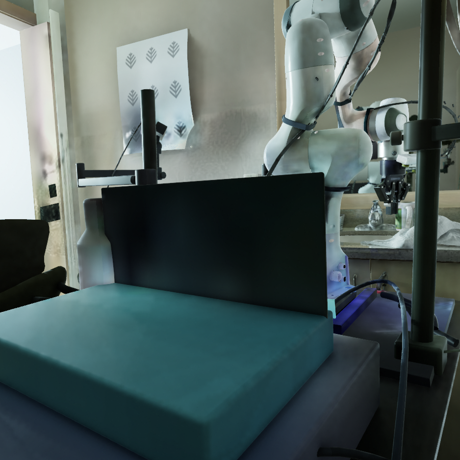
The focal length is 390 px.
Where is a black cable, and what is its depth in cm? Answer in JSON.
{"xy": [331, 453], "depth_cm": 35.1}
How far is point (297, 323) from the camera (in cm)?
45.0
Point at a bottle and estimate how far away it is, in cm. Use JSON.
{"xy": [96, 243], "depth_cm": 68.8}
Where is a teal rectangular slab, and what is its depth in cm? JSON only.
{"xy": [128, 372], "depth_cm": 35.0}
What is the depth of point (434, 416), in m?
0.501
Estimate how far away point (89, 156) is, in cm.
233.6
